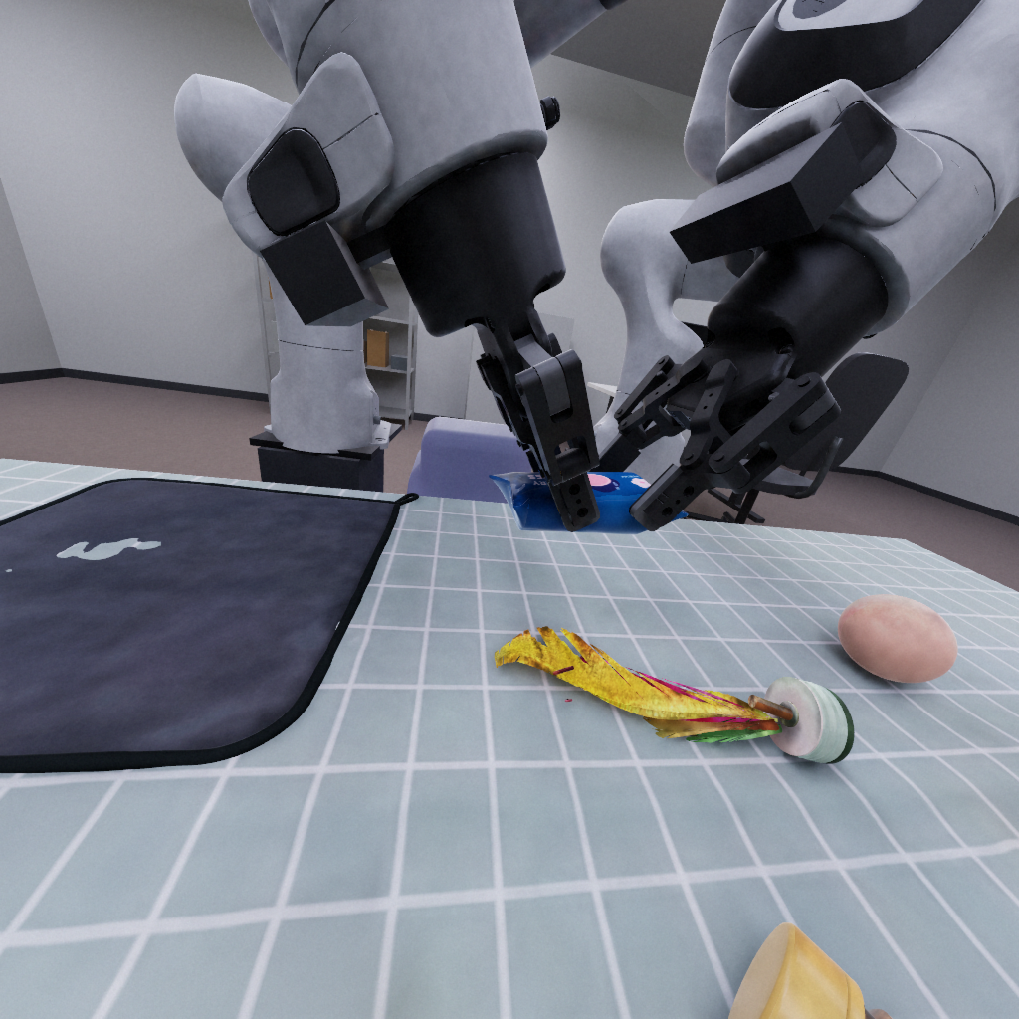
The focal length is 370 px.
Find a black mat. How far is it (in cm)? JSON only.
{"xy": [215, 678], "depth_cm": 20.1}
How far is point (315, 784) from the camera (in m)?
0.161
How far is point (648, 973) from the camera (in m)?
0.128
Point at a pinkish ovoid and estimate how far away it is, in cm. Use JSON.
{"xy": [916, 646], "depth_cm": 25.2}
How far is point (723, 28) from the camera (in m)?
0.427
